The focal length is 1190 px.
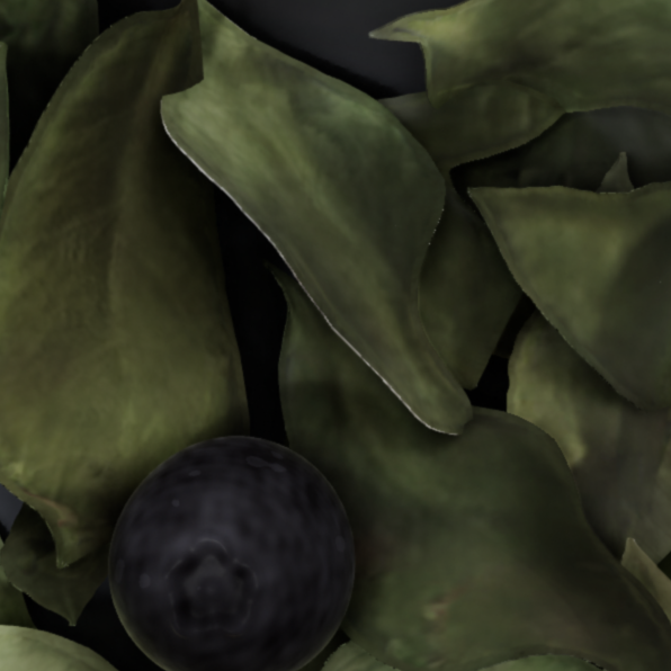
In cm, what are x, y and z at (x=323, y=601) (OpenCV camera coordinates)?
(-0.1, 1.8, 8.1)

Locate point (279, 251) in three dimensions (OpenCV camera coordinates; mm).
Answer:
(-4, -6, 92)

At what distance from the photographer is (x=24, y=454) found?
8.5 centimetres

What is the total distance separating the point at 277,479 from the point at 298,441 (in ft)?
0.055

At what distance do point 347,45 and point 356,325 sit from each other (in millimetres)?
29

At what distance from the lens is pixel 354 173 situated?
101mm

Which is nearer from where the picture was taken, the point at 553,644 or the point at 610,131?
the point at 553,644

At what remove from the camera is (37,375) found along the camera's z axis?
0.086 meters

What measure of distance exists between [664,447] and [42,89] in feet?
0.195

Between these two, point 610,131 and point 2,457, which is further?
point 610,131

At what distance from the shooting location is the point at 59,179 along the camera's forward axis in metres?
0.089

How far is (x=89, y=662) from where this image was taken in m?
0.097

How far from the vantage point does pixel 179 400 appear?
0.093 m

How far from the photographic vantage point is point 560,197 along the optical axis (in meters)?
0.093

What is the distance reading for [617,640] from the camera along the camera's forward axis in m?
0.086

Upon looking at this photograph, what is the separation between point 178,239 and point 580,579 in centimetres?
4.1
